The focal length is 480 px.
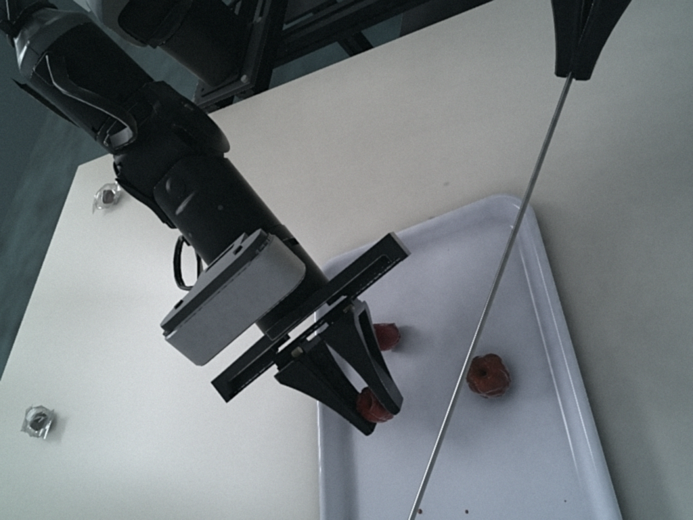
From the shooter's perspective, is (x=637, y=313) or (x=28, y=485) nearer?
(x=637, y=313)

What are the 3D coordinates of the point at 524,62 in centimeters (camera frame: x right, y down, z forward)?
(14.6, -16.1, 39.1)

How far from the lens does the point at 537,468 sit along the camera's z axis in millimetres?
282

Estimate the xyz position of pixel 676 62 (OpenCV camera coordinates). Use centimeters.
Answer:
(22.1, -13.2, 32.0)

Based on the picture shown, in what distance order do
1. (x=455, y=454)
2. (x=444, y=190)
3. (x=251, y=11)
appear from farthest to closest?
(x=251, y=11), (x=444, y=190), (x=455, y=454)

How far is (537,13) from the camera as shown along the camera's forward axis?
0.401 metres

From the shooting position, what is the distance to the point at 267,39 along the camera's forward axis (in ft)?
2.114

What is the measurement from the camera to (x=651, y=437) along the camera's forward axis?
0.259 m

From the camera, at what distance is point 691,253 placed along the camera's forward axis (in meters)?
0.277

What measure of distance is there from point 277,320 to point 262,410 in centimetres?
16.4

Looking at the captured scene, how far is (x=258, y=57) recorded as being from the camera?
0.611 metres

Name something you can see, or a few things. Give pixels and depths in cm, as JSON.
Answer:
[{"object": "crumpled silvery wrapper", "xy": [40, 423], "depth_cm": 61.5}, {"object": "metal skewer", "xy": [457, 390], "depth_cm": 19.8}, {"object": "dark red date", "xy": [496, 381], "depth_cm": 29.2}]

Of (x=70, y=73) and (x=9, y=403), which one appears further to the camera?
(x=9, y=403)

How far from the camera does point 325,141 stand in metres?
0.505

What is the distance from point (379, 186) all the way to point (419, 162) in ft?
0.139

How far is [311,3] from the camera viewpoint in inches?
25.14

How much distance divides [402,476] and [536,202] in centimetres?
21.4

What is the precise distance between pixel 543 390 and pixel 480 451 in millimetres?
56
